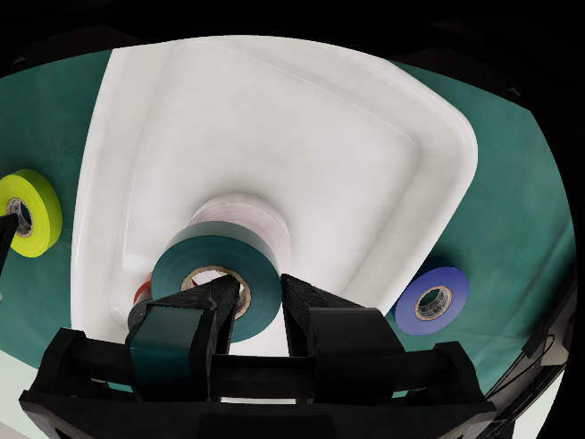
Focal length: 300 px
left shift needed to align gripper with the yellow tape seen at (46,206)? (Y/N)
Y
Looking at this wrist-camera photo, should the end effector go up or down to be pointed right at the yellow tape seen at (46,206)?
up
How deep is the yellow tape seen at (46,206) relative to the fingertips, in the gripper's pointing direction (inches)?
~1.8 in
